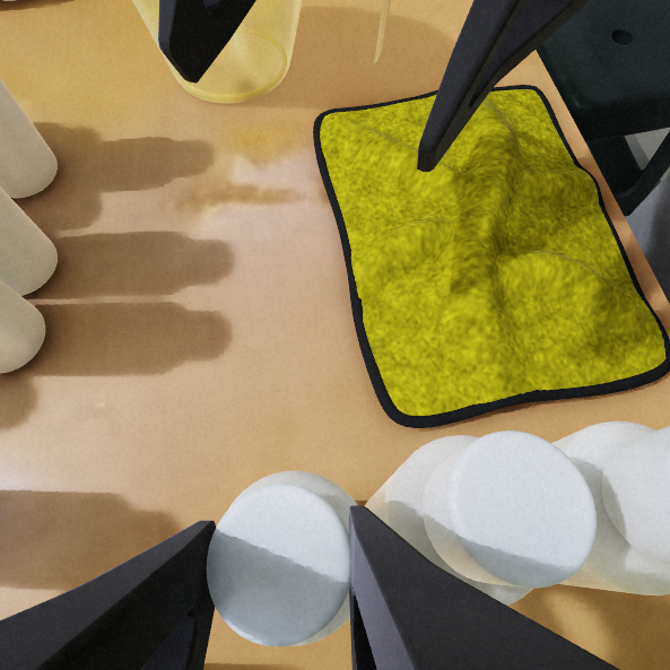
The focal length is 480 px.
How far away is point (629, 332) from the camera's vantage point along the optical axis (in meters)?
0.228

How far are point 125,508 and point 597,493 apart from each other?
181mm

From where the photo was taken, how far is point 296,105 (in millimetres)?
295

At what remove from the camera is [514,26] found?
11.6cm

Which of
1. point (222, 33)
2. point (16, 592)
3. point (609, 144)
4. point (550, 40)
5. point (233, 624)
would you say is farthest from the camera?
point (609, 144)

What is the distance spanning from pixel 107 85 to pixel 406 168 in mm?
201

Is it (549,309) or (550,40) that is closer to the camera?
(549,309)

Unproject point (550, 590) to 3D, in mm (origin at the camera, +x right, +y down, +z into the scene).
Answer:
(87, 103, 197)

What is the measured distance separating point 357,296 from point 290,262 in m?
0.042

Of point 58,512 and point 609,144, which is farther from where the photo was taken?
point 609,144

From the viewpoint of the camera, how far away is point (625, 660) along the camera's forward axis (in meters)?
0.188

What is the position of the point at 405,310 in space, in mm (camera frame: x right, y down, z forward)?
(34, -12, 232)

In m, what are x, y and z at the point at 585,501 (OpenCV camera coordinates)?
(0.043, 0.029, 0.084)

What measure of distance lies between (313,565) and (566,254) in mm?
215

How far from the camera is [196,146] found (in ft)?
0.925

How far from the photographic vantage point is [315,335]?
0.237 metres

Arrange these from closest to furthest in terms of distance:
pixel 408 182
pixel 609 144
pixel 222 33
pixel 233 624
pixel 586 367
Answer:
pixel 233 624 < pixel 222 33 < pixel 586 367 < pixel 408 182 < pixel 609 144

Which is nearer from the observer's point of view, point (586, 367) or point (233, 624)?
point (233, 624)

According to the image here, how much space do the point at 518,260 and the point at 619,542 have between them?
14.8cm

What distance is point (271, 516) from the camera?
0.082 m

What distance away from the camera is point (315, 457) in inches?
8.46

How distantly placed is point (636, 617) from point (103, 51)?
1.378ft

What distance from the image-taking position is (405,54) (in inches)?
12.35
